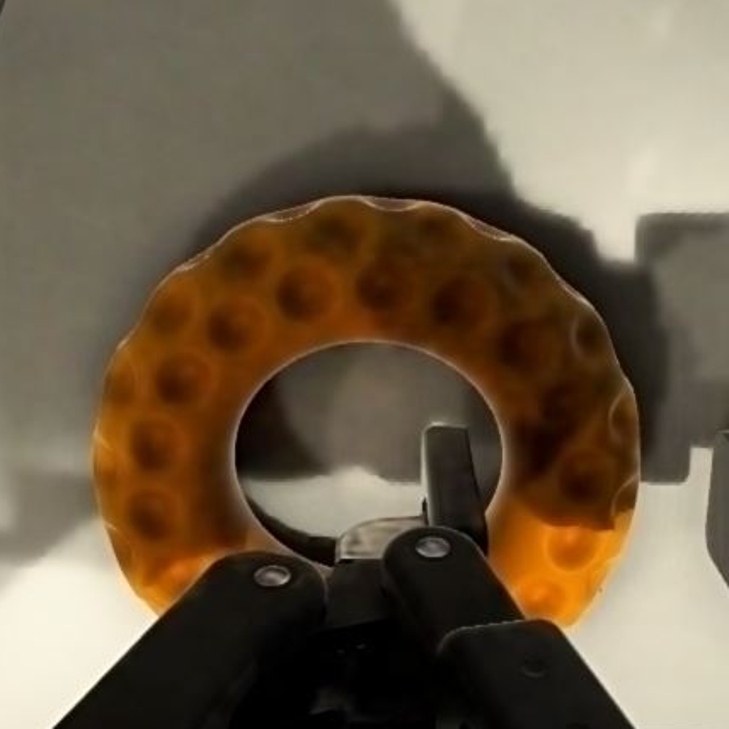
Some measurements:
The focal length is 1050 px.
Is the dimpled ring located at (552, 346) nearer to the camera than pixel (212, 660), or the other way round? Pixel (212, 660)
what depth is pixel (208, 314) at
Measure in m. 0.155 meters
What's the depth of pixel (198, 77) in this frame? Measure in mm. 165 millimeters
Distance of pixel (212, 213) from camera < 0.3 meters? Yes
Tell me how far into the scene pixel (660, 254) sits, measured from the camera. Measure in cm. 17.3 centimeters
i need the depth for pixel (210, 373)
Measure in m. 0.158 meters
